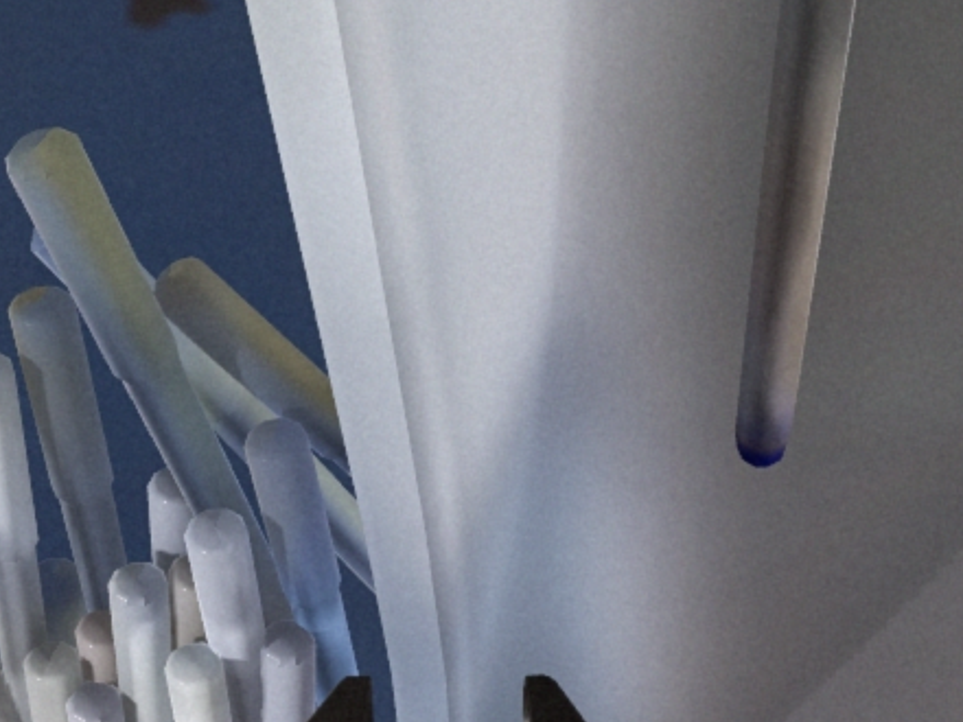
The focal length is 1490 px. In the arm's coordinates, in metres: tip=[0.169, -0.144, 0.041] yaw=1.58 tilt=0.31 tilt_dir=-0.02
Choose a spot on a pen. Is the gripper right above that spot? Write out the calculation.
Pen: at (103, 712)
Where the gripper would land: (449, 631)
Gap right in the image ~ -0.065 m
Gap up in the image ~ -0.093 m
Image right, in the arm's axes = (cos(yaw), sin(yaw)) = (cos(1.58), sin(1.58)) = (-0.009, 1.000)
Image up, in the arm's axes = (-sin(yaw), cos(yaw)) = (-1.000, -0.009)
Move = gap right * image right + gap up * image up = -0.065 * (-0.009, 1.000) + (-0.093) * (-1.000, -0.009) = (0.094, -0.064) m
Goal = tip + move = (0.169, -0.144) + (0.094, -0.064) = (0.263, -0.208) m
Length of the move = sqrt(0.094**2 + (-0.064)**2) = 0.114 m
Lined up (within 0.02 m)? 0.114 >= 0.02, so no
